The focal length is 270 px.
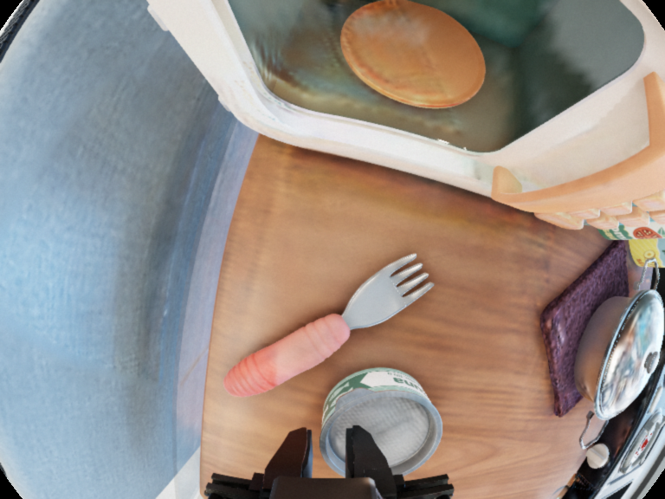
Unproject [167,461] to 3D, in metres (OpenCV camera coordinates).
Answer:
(-0.210, 0.270, 0.230)

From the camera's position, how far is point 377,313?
0.464 feet

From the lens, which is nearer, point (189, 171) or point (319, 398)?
point (319, 398)

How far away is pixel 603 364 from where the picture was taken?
10.0cm

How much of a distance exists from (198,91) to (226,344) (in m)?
0.196

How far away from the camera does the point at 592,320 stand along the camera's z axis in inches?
5.09

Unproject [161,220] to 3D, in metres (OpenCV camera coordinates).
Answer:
(-0.138, -0.023, 0.191)

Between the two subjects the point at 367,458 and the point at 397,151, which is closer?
the point at 367,458

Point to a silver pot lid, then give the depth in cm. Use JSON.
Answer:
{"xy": [622, 363], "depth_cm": 9.2}

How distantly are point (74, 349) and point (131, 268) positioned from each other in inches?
3.00

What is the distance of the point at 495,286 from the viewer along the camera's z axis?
146 mm

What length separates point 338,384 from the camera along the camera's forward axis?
14.4 cm

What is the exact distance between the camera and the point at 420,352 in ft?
0.481

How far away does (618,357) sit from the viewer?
0.309 feet

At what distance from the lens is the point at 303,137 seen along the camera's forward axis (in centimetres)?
12.3

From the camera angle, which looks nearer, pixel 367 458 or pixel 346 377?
pixel 367 458

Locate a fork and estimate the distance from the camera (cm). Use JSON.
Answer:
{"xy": [242, 379], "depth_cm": 12.9}

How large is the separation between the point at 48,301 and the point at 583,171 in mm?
275

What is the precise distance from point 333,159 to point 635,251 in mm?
277
